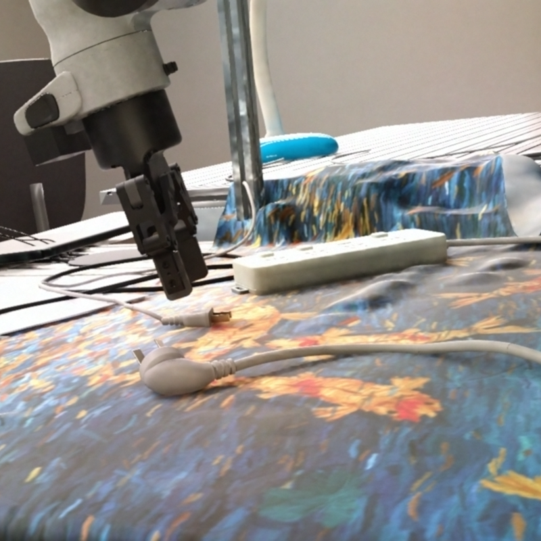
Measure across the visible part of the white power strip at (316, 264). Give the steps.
Real size ≈ 21.5 cm
Endpoints: (234, 279), (448, 242)
Apparent size = sqrt((448 - 234)^2 + (279 - 242)^2) = 217 px
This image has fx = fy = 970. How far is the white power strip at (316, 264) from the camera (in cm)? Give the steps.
Depth = focal length * real size / apparent size = 970 * 21.5 / 217 = 96.1 cm
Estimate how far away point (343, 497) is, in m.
0.447
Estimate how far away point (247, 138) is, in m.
1.242
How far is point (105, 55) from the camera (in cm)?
77.0
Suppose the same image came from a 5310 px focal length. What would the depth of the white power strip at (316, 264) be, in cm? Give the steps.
Depth = focal length * real size / apparent size = 5310 * 21.5 / 217 = 526.1 cm
